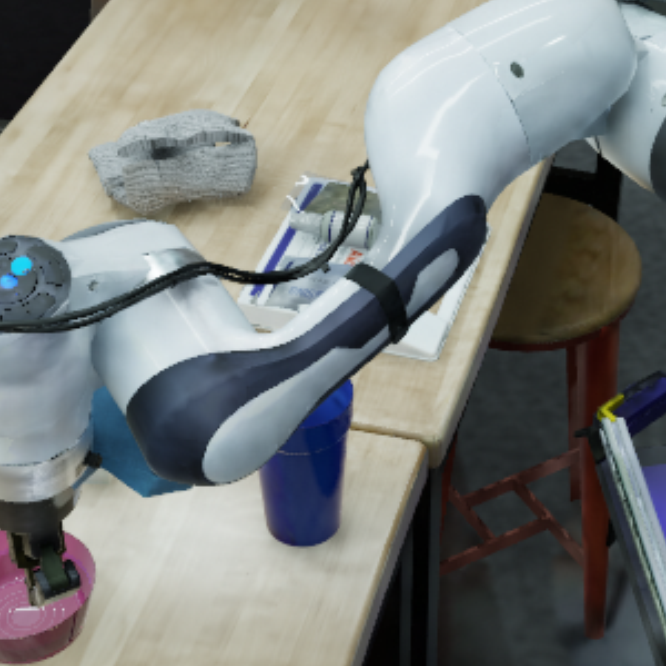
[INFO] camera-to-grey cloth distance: 1.72m
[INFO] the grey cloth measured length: 0.17m
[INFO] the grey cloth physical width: 0.09m
